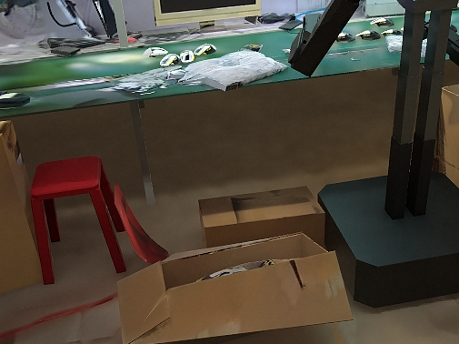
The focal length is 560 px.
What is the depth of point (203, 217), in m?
2.40
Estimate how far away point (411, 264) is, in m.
2.08
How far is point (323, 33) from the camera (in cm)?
201.4
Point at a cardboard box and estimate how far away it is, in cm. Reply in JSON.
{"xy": [311, 278], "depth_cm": 207.1}
